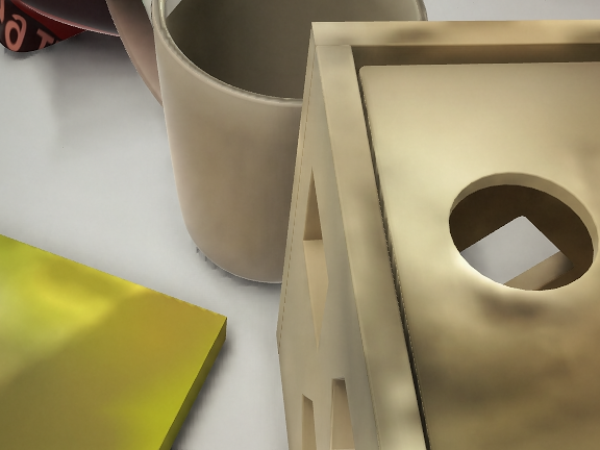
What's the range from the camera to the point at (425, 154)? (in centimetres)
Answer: The point at (425, 154) has a depth from the camera of 29.2 cm.
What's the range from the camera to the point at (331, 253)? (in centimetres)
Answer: The point at (331, 253) has a depth from the camera of 28.8 cm.
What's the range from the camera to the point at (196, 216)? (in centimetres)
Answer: The point at (196, 216) has a depth from the camera of 40.8 cm.
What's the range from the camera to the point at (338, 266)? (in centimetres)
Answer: The point at (338, 266) has a depth from the camera of 27.9 cm.
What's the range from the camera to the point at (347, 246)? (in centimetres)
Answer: The point at (347, 246) has a depth from the camera of 26.6 cm.
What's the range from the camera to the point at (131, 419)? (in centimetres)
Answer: The point at (131, 419) has a depth from the camera of 37.8 cm.
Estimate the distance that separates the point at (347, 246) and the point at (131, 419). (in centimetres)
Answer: Measured point to point, the point at (347, 246) and the point at (131, 419) are 13.9 cm apart.
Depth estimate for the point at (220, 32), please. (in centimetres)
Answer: Seen from the camera, the point at (220, 32) lies at a depth of 41.4 cm.
